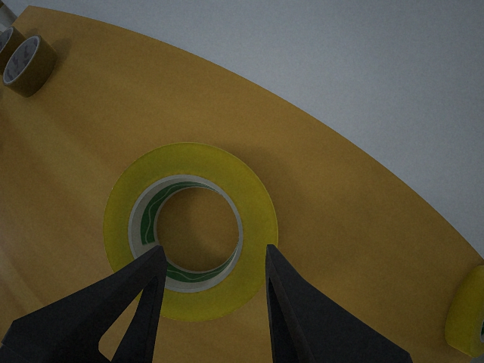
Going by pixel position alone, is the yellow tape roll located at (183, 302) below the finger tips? Yes.
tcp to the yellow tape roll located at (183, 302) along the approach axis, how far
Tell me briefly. Around 0.013 meters to go.
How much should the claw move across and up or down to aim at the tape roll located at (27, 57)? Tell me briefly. Just 0.335 meters left and 0.160 meters up.
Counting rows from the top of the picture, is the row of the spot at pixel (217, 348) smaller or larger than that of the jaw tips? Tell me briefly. The row number is larger for the spot at pixel (217, 348).
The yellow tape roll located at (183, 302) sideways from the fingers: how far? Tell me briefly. 0.028 meters left.
